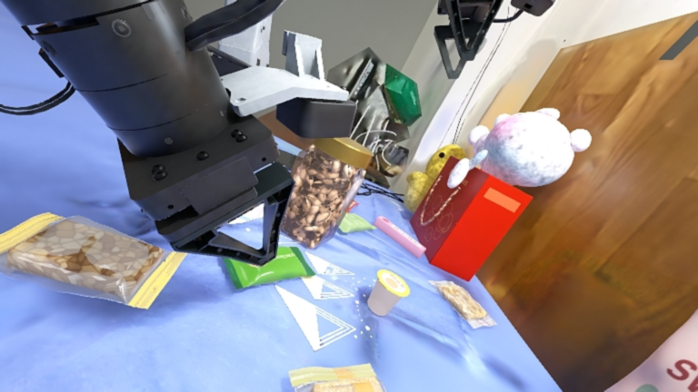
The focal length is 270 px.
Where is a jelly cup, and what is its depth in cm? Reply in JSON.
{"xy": [387, 283], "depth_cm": 28.8}
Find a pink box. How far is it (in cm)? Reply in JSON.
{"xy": [402, 240], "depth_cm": 50.6}
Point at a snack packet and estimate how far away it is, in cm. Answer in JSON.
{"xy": [96, 254], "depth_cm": 18.4}
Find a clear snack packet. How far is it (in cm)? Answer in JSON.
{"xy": [459, 299], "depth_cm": 38.7}
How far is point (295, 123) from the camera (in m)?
0.167
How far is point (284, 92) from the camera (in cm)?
14.5
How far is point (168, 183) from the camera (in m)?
0.115
